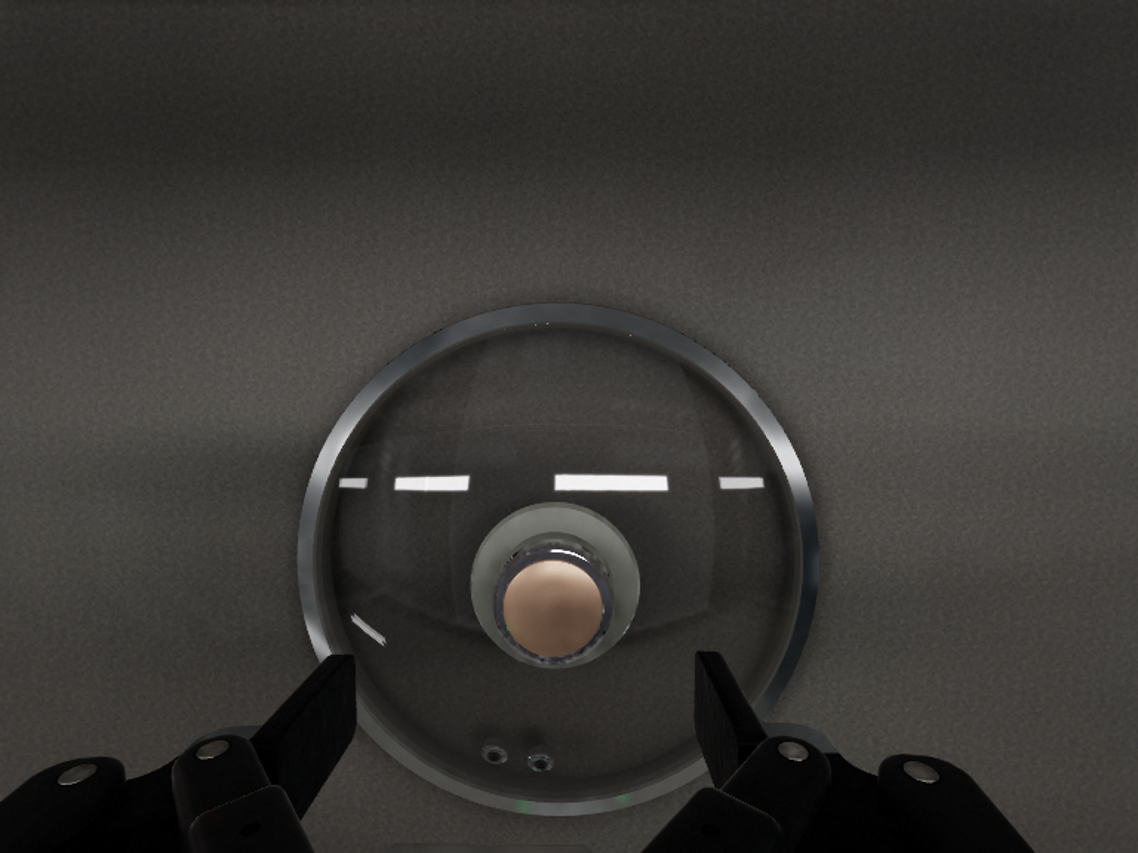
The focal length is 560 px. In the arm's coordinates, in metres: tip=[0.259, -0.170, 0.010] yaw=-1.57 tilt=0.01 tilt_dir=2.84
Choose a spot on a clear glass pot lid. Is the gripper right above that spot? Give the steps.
Clear glass pot lid: pixel (655, 483)
Where the gripper would land: (541, 592)
Gap right in the image ≈ 0.048 m
Gap up in the image ≈ 0.036 m
Image right, in the arm's axes = (cos(yaw), sin(yaw)) = (cos(-1.57), sin(-1.57)) = (0.001, -1.000)
Image up, in the arm's axes = (-sin(yaw), cos(yaw)) = (1.000, 0.001)
Move = gap right × image right + gap up × image up = 0.048 × (0.001, -1.000) + 0.036 × (1.000, 0.001) = (0.036, -0.048) m
Goal = tip + move = (0.259, -0.170) + (0.036, -0.048) = (0.295, -0.218) m
Length of the move = √(0.036² + (-0.048)²) = 0.060 m
Lined up (within 0.02 m)? 0.060 ≥ 0.02, so no
